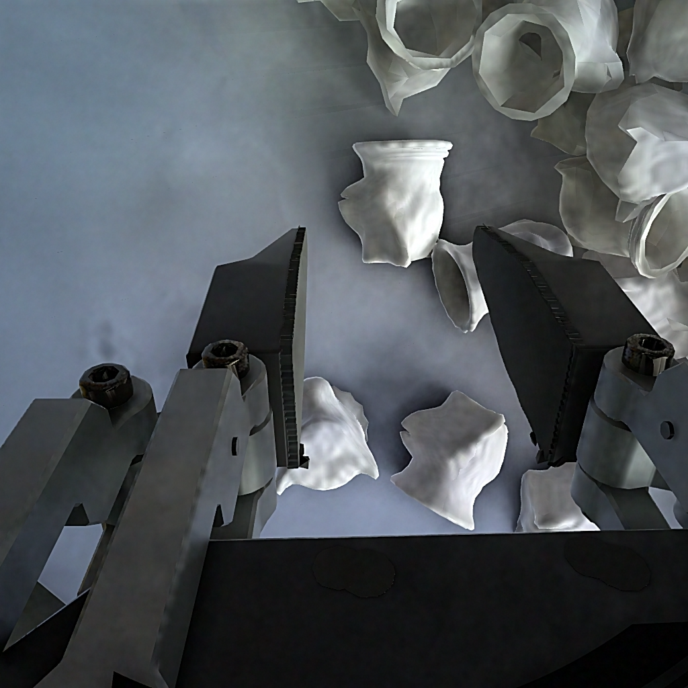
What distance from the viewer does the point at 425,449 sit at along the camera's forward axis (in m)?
0.165

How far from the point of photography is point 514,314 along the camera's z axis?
10.5cm

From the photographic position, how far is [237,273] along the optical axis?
98 mm

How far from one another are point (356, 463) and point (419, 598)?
0.104 metres

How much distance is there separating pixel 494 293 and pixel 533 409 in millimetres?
29

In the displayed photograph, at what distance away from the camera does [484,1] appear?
0.152 metres

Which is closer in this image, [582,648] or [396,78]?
[582,648]

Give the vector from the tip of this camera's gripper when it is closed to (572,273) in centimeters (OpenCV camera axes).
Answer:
(2.6, 1.2, -3.8)

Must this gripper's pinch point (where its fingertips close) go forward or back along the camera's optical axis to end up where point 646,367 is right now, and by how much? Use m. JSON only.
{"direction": "back", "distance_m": 0.064}

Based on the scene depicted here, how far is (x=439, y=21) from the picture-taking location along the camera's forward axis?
154 millimetres

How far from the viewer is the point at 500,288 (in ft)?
0.373

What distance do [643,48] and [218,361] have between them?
0.124 meters

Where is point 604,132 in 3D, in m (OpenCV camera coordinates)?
(0.058, -0.047, 0.138)

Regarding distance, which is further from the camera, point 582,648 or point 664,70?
point 664,70

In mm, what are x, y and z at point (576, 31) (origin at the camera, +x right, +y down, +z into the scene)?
(50, -67, 133)

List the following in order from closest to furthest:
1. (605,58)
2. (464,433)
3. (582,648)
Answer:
(582,648) < (605,58) < (464,433)

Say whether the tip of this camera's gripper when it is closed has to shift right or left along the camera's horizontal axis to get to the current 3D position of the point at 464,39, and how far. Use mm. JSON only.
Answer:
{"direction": "right", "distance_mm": 18}

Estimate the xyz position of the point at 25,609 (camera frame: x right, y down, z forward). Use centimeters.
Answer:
(-20.0, 16.6, 39.2)

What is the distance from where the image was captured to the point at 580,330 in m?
0.083

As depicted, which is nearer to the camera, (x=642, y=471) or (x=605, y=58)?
(x=642, y=471)

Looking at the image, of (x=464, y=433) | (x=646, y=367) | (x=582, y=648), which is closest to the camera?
(x=582, y=648)

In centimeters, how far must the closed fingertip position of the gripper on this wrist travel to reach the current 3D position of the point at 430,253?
3.8

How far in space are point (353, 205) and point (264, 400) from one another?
3.93 inches

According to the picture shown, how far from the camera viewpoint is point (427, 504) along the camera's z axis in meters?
0.158

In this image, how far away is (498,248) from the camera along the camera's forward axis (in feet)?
0.376

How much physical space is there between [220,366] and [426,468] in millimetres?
104
